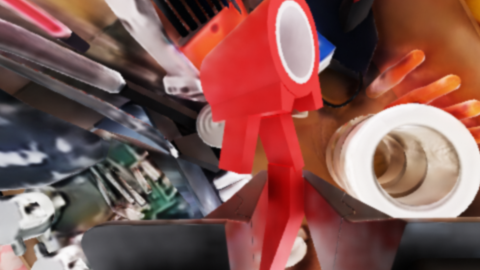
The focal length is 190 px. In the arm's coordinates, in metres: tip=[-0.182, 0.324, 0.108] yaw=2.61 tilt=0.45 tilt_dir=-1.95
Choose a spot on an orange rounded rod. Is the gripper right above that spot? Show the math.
Orange rounded rod: pixel (379, 83)
Where the gripper would land: (281, 172)
Offset right in the picture ~ 0.085 m
Offset up in the picture ~ 0.076 m
Picture right, in the arm's axes = (cos(yaw), sin(yaw)) = (cos(2.61), sin(2.61)) = (-0.862, 0.507)
Picture up, in the arm's axes = (-sin(yaw), cos(yaw)) = (-0.507, -0.862)
Move = offset right * picture right + offset up * picture up = 0.085 * (-0.862, 0.507) + 0.076 * (-0.507, -0.862) = (-0.112, -0.022) m
Goal = tip + move = (-0.182, 0.324) + (-0.112, -0.022) = (-0.294, 0.302) m
Distance to move = sqrt((-0.112)**2 + (-0.022)**2) = 0.114 m
Lined up (within 0.02 m)? 0.114 >= 0.02, so no
